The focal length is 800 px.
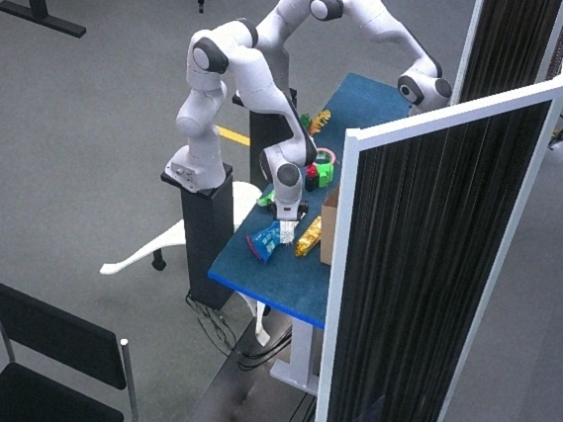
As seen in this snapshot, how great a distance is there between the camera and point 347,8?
2.641 metres

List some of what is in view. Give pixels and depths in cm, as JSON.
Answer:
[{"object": "blue snack bag", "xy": [259, 244], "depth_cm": 269.3}, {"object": "gold snack pack", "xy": [311, 233], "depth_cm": 270.8}]

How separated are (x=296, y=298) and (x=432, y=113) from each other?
112.2 centimetres

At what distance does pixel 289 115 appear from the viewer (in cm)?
242.9

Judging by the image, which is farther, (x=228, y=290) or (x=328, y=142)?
(x=228, y=290)

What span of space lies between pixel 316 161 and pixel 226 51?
791 mm

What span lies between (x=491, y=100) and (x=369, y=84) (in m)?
1.701

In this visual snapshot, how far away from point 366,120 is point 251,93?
920 mm

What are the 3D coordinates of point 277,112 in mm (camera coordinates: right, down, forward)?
(-12, -298, 2409)

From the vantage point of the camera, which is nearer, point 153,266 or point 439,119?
point 439,119

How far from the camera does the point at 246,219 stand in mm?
2801

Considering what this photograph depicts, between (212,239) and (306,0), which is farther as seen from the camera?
(212,239)

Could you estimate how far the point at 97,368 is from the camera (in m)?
2.438

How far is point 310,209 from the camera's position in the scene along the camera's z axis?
2843mm

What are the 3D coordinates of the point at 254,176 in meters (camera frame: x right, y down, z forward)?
(-0.116, -0.151, 3.486)

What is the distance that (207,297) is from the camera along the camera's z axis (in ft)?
11.048

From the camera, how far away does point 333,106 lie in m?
3.212

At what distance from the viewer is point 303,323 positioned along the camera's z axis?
2846mm
